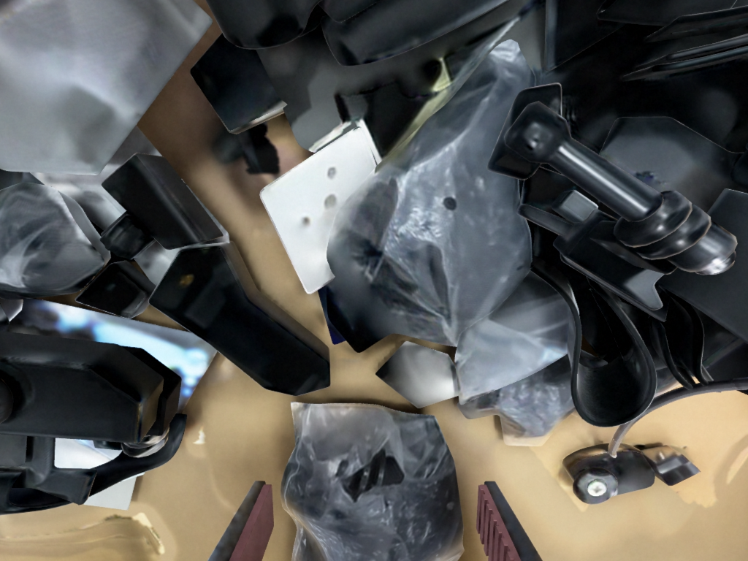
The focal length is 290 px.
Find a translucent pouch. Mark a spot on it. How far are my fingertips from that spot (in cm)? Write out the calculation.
Where the fingertips would meet: pixel (374, 476), depth ≈ 12.9 cm
Translucent pouch: pixel (527, 321), depth ≈ 12.2 cm
Forward = object depth − fingertip depth = 12.2 − 12.9 = -0.7 cm
Right of the fingertips ≈ 6.5 cm
Down from the fingertips ≈ -7.0 cm
Straight-line distance = √(forward² + right² + down²) = √((-0.7)² + 6.5² + (-7.0)²) = 9.6 cm
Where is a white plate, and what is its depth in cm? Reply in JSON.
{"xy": [350, 160], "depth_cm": 12.1}
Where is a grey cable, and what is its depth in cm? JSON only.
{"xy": [719, 387], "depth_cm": 9.6}
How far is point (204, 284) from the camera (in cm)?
12.2
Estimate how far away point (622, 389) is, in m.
0.11
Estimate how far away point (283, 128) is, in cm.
14.3
